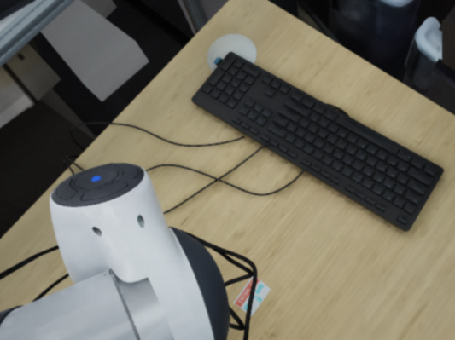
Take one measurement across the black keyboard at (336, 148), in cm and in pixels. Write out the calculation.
Physical size ≈ 44.1 cm
Opposite edges: (210, 75), (426, 201)
Size in the image = √((426 - 210)² + (201 - 75)²) = 250 px
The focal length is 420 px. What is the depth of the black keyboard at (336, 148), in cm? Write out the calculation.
Depth = focal length · physical size / size in the image = 420 · 44.1 / 250 = 74.1 cm
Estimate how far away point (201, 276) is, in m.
0.298
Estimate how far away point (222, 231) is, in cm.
71.4
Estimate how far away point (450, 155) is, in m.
0.714
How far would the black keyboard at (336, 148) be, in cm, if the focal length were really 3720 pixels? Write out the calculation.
Depth = focal length · physical size / size in the image = 3720 · 44.1 / 250 = 656.2 cm
